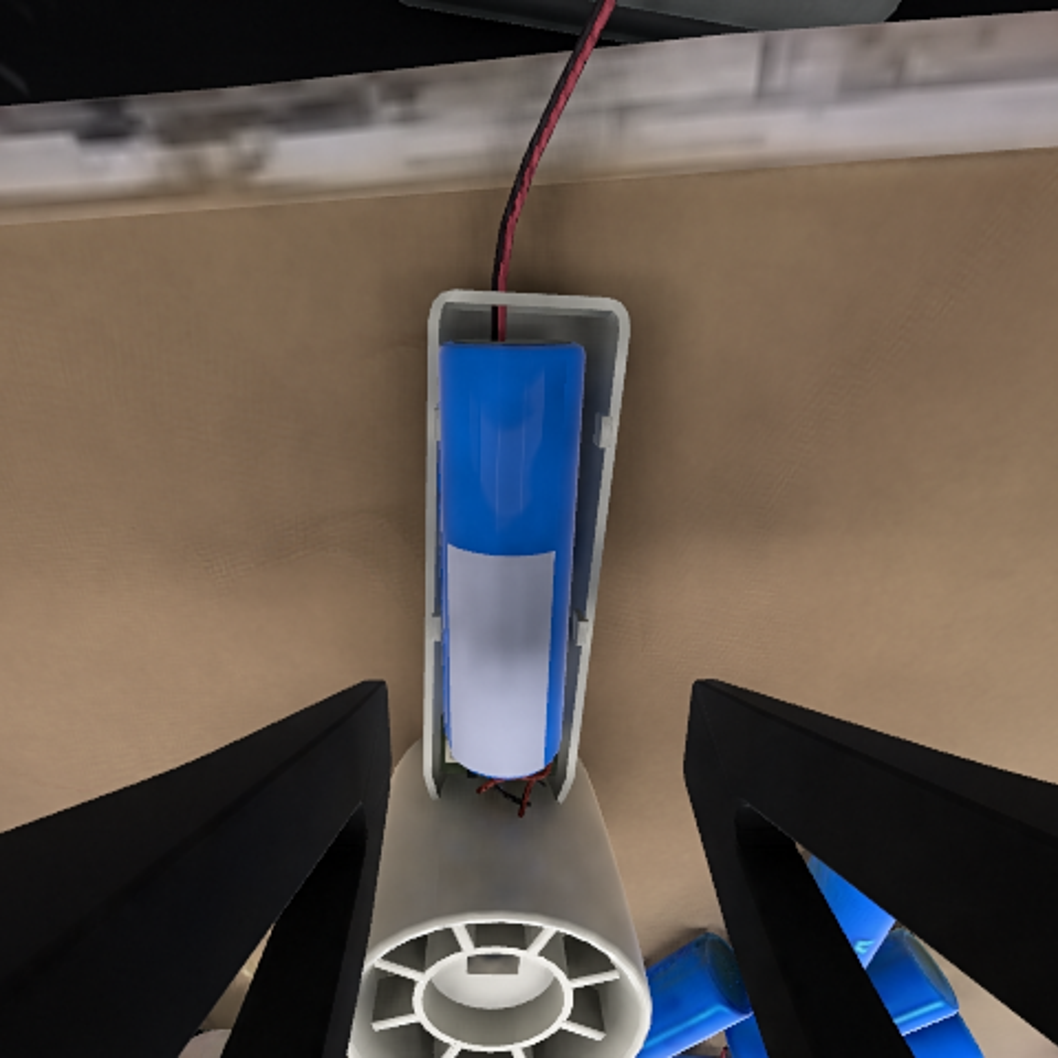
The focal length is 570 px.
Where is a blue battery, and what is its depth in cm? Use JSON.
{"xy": [488, 497], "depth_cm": 8.4}
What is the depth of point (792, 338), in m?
0.100
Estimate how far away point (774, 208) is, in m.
0.091
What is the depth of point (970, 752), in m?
0.149
